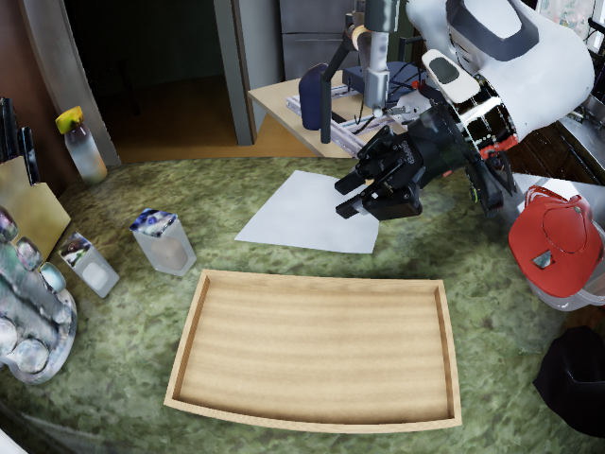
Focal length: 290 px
distance from the bottle at pixel (x=96, y=169) to the wooden tray wall at pixel (x=401, y=427) is roughly 722 mm
From the lens, the bottle at pixel (x=96, y=169) is about 544 mm away.
The distance from the camera to point (x=270, y=93) minus the distance to the wooden tray wall at pixel (x=401, y=427) comes out to 830 mm.
Of point (x=521, y=205) and the shaker at pixel (x=170, y=255), the more remote from the camera is point (x=521, y=205).
The range from the camera to point (x=506, y=78) is 208 mm.
As the crow flies, point (x=521, y=205) to the shaker at pixel (x=170, y=255) is 609 mm.
The distance from the camera to point (x=517, y=327) is 303 mm.
The distance from the camera to point (x=444, y=449) is 221 mm.
